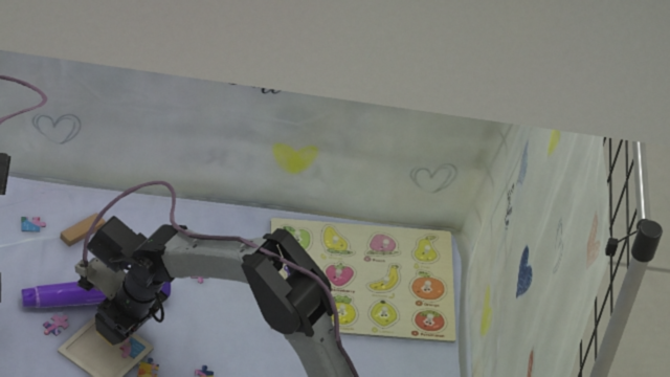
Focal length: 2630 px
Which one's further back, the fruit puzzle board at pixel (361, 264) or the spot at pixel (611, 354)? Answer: fruit puzzle board at pixel (361, 264)
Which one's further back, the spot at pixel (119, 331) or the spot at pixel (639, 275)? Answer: spot at pixel (119, 331)
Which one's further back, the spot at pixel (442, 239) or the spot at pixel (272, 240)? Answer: spot at pixel (442, 239)
